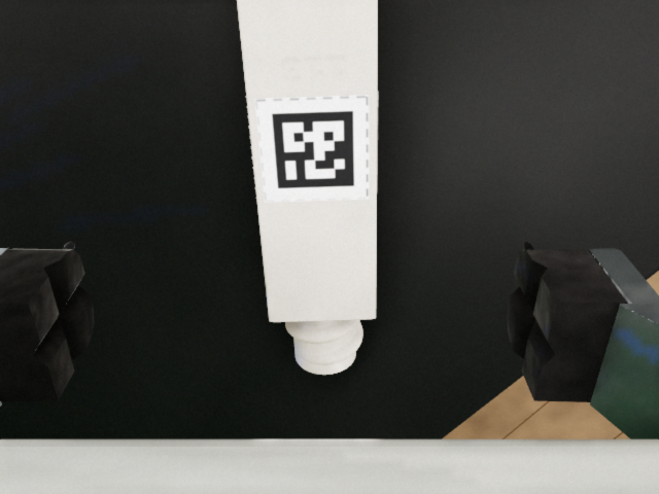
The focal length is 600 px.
nearest to cam (the point at (628, 403)|the white rectangular block at pixel (310, 261)): point at (628, 403)
range to the point at (316, 279) (inches): 6.6
the point at (559, 90) vs the point at (503, 331) closest: point at (559, 90)
